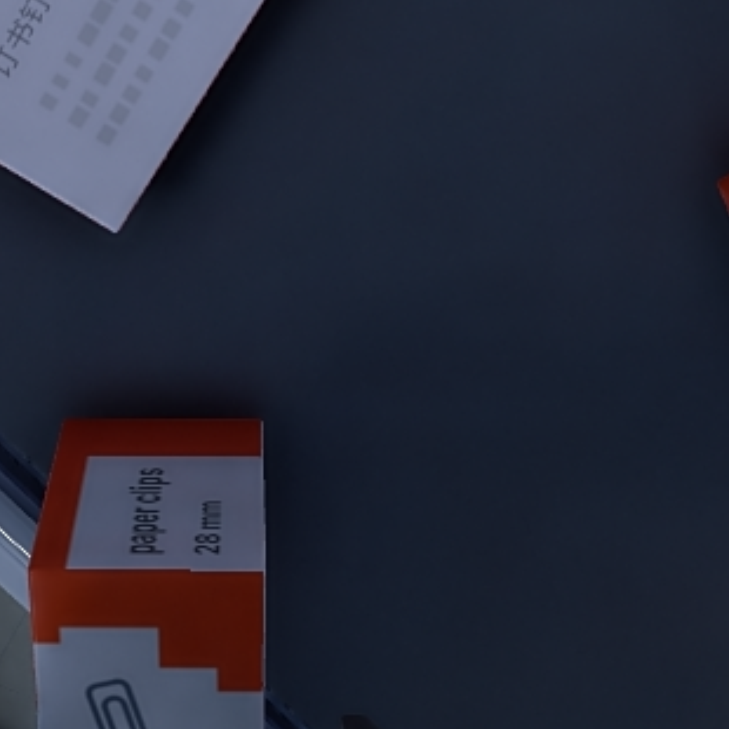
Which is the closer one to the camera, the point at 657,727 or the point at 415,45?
the point at 415,45

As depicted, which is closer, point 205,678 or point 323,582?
point 205,678

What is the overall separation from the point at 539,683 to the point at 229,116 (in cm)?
8.7

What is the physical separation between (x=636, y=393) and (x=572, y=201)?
2.6 cm

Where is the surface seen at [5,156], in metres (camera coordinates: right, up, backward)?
(-0.037, 0.022, -0.166)

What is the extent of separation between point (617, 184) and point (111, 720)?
0.08 metres

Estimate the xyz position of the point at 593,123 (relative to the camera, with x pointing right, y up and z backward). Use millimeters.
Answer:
(25, 27, -184)

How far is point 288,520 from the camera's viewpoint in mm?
201

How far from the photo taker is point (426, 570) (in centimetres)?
20.5

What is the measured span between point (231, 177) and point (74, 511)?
0.139 feet

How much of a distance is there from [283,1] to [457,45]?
0.02 metres

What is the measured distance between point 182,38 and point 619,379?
0.07 m

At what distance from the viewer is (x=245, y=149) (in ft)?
0.60

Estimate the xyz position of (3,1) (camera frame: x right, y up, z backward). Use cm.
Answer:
(-3.6, 3.6, -16.0)

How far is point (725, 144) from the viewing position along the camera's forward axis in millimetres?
186

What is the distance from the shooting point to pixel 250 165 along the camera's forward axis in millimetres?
183

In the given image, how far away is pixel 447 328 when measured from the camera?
7.57 inches

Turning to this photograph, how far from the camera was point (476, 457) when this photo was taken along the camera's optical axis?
19.9 cm

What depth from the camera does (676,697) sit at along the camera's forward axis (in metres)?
0.22

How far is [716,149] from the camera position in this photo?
18.7 centimetres
